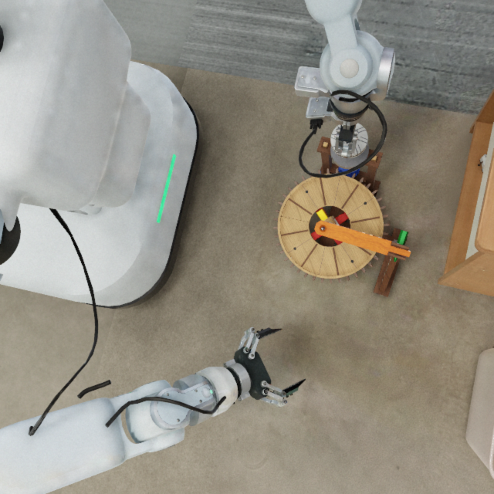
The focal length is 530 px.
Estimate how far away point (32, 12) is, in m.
0.621
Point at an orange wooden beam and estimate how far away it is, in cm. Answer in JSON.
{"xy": [346, 232], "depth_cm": 109.7}
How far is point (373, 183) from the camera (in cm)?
127.8
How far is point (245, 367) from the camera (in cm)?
90.4
